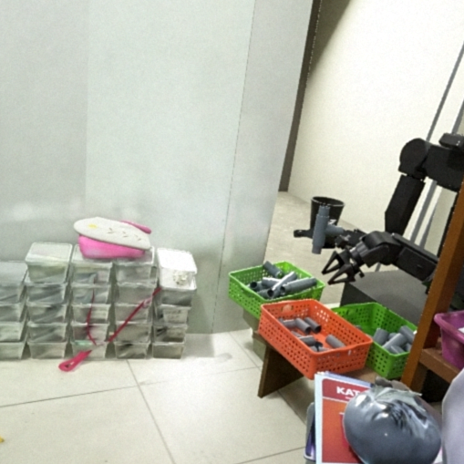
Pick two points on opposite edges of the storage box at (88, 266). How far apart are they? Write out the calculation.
Physical span ≈ 11.5 cm
Opposite edges: (71, 261), (109, 273)
Span in the image = sqrt((109 - 71)^2 + (273 - 261)^2) = 40 px
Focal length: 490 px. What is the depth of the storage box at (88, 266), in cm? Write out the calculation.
Distance from the camera = focal length * physical span / span in the image = 490 * 11.5 / 40 = 140.9 cm
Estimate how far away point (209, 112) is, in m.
1.572
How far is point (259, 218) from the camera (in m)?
1.789
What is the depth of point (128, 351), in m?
1.650
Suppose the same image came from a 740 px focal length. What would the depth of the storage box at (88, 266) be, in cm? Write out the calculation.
Distance from the camera = focal length * physical span / span in the image = 740 * 11.5 / 40 = 212.8 cm
